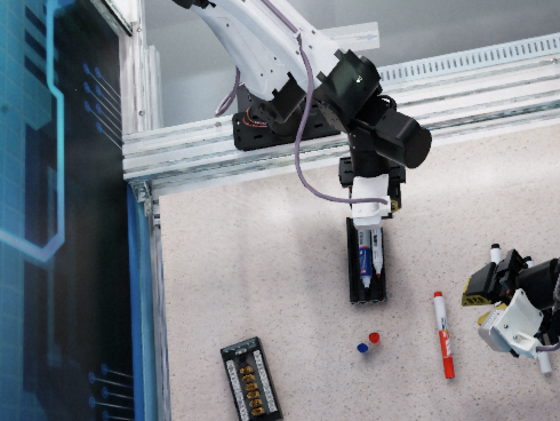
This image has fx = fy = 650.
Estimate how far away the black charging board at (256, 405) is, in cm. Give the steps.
Physical size ≈ 7.2 cm
Edge pixels: (236, 412), (278, 399)
Size in pixels = √((278 − 236)² + (412 − 399)²) = 44 px
Distance from the camera = focal length × physical size ÷ size in pixels = 650 × 7.2 ÷ 44 = 106.4 cm
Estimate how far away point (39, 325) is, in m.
0.87
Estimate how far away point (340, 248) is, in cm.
110.8
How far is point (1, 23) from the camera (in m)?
0.89
